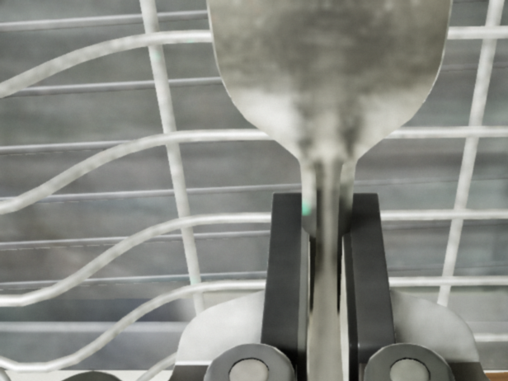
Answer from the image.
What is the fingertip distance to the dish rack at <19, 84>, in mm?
Looks like 78 millimeters.
